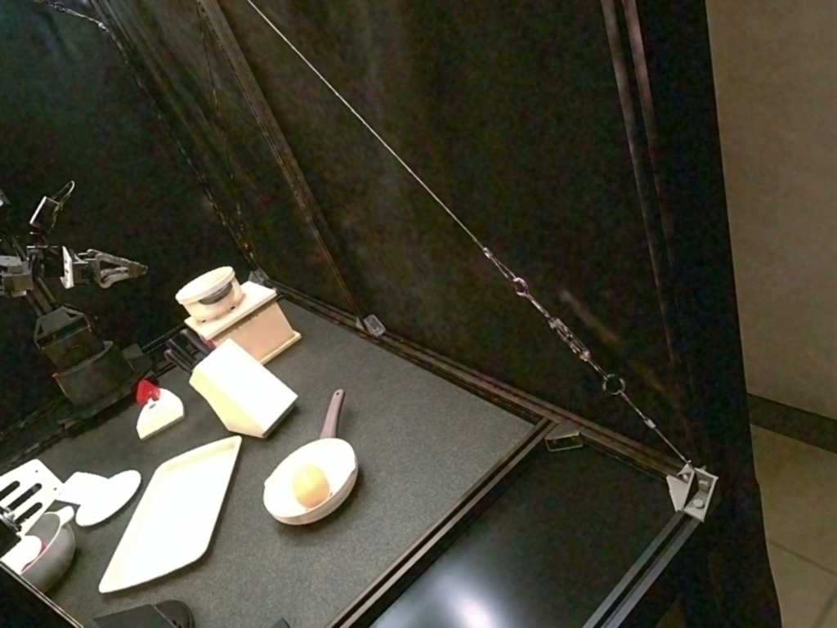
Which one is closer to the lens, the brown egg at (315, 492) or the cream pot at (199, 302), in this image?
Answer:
The brown egg
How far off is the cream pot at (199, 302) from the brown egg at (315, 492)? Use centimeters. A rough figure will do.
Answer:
51 cm
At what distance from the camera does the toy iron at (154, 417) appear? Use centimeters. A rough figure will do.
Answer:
93 cm
